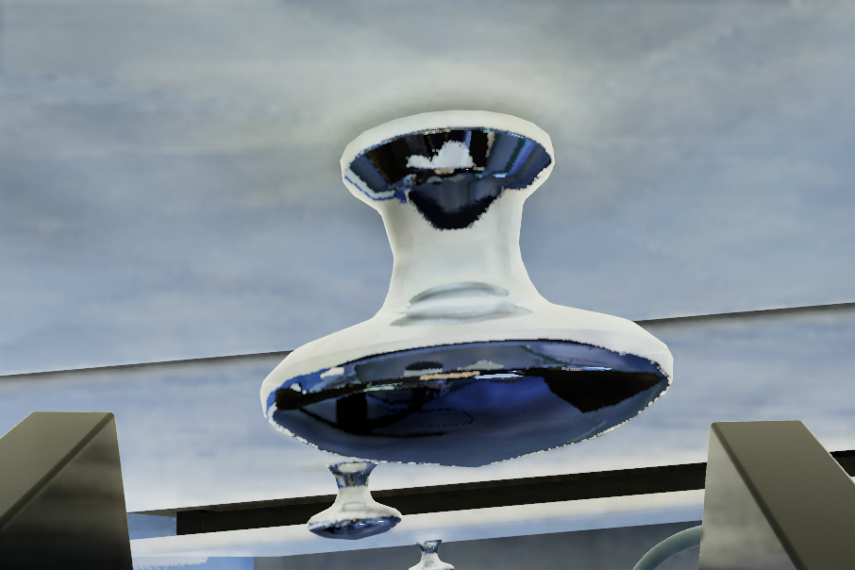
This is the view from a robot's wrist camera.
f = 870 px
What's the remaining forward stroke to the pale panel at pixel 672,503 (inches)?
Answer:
~12.6 inches
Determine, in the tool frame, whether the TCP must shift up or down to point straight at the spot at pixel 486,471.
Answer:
down
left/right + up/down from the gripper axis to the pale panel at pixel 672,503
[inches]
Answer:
3.9 inches right; 6.9 inches down
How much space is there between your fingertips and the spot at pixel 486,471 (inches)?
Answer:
~11.9 inches
